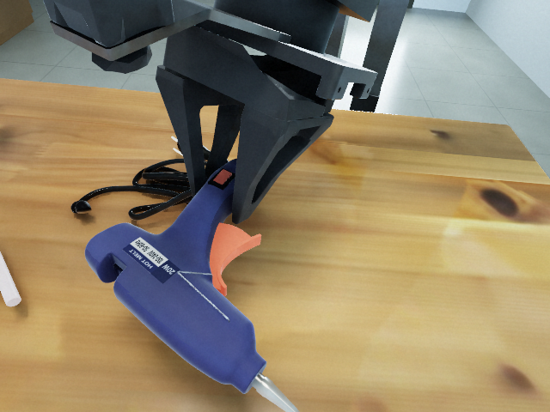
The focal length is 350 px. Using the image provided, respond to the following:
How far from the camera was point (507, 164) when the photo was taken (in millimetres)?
357

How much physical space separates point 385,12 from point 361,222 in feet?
1.509

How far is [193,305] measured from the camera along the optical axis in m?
0.147

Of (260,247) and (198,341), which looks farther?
(260,247)

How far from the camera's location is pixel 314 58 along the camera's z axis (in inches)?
5.16

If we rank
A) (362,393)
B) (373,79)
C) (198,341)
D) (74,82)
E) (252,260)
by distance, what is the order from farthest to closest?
1. (74,82)
2. (252,260)
3. (362,393)
4. (373,79)
5. (198,341)

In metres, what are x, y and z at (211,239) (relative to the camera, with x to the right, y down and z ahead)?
(-0.033, 0.018, 0.181)

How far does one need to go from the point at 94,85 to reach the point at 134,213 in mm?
1800

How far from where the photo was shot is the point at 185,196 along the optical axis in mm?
262

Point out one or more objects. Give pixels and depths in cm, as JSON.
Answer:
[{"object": "blue glue gun", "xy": [202, 318], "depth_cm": 14.4}, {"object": "black power cord", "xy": [177, 184], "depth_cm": 29.4}]

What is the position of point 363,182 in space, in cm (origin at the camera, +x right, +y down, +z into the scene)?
(8.2, -2.2, 32.0)

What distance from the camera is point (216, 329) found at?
0.467ft

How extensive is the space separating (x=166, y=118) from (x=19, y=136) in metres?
0.134

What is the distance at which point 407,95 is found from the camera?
1947mm

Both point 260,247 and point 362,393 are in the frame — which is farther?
point 260,247

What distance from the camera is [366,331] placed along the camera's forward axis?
0.728ft

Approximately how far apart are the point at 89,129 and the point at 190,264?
250 mm

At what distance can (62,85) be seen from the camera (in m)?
0.392
